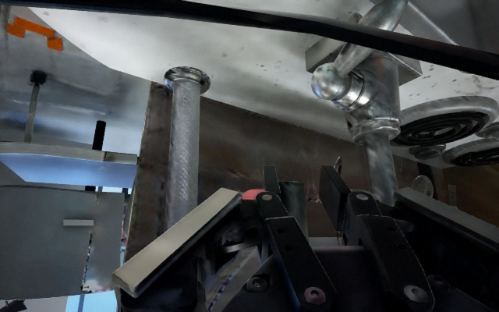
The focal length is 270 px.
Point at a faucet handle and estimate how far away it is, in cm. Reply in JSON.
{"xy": [334, 85], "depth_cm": 18.6}
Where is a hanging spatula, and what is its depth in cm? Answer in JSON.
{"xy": [454, 194], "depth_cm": 45.0}
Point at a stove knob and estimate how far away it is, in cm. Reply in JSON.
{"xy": [422, 154], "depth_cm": 45.9}
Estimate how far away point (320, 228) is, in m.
0.341
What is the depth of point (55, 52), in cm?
104.7
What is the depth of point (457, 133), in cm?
36.5
